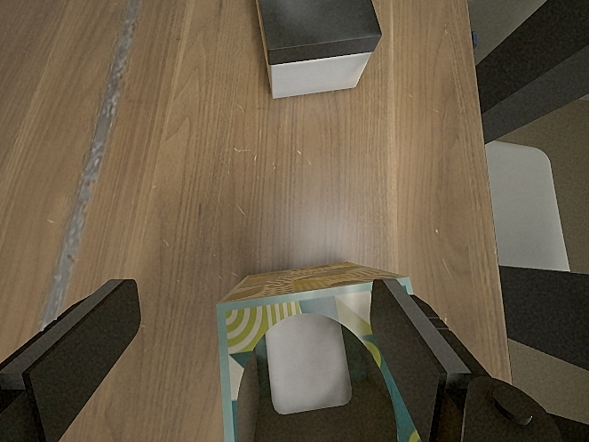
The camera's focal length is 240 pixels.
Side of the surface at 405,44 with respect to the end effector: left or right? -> Right
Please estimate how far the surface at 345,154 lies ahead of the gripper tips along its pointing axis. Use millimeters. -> Around 210 mm
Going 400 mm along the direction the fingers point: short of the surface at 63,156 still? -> No
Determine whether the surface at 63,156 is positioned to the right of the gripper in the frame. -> No
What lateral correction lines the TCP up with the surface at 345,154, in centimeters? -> Right 9 cm
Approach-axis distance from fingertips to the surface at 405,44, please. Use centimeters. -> Around 28 cm
